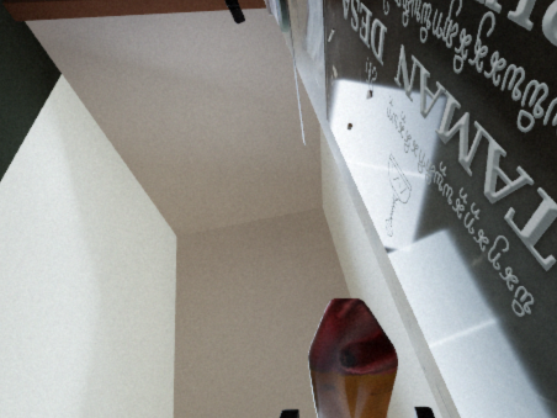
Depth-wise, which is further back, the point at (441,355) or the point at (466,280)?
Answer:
the point at (441,355)
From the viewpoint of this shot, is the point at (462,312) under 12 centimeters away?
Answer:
no
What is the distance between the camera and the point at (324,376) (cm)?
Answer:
13.1 centimeters
